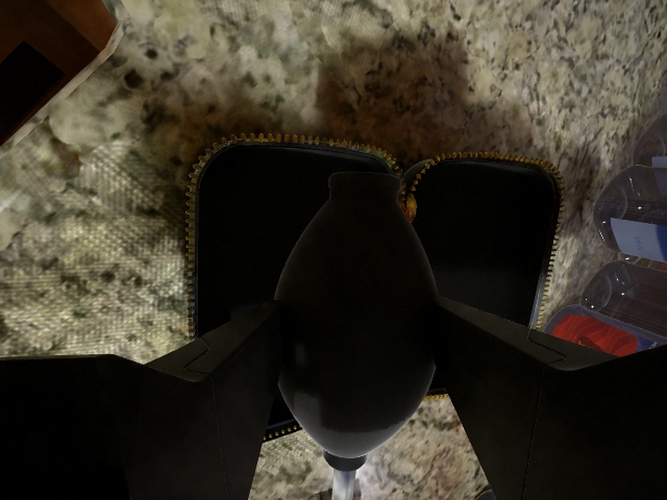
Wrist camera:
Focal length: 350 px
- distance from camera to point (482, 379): 3 inches
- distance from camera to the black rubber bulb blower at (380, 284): 4 inches
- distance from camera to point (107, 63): 5 inches
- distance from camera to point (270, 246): 7 inches
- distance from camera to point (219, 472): 2 inches
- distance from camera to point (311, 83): 7 inches
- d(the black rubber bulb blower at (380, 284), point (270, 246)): 4 inches
